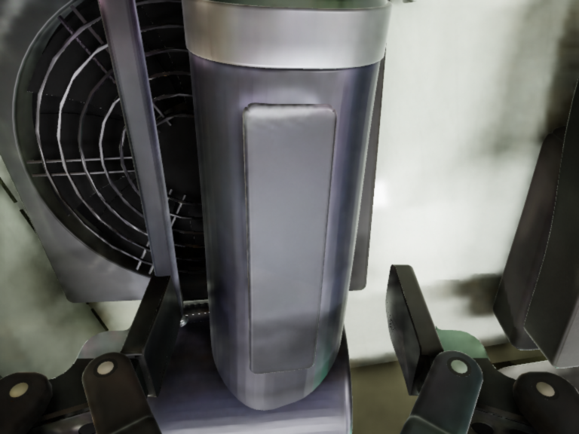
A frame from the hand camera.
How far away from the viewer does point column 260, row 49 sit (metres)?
Close to 0.083 metres.

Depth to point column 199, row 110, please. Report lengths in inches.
Point column 199, row 110 sits about 3.9 inches away.

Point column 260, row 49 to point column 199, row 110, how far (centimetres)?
Approximately 2.4 centimetres.

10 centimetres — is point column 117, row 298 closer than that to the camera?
No

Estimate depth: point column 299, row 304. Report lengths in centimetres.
It's about 12.0 centimetres away.

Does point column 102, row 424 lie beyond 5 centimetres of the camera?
Yes

